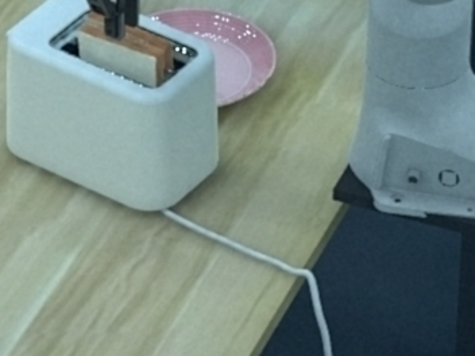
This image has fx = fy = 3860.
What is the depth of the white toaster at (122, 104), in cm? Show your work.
Real size ≈ 25.0 cm
Edge pixels: (8, 57), (216, 144)
Apparent size = √((216 - 8)² + (144 - 57)²) = 225 px
Distance = focal length · real size / apparent size = 3860 · 25.0 / 225 = 428.9 cm
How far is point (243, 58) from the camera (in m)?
4.46
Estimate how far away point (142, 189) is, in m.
4.22
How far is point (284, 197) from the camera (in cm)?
425.7
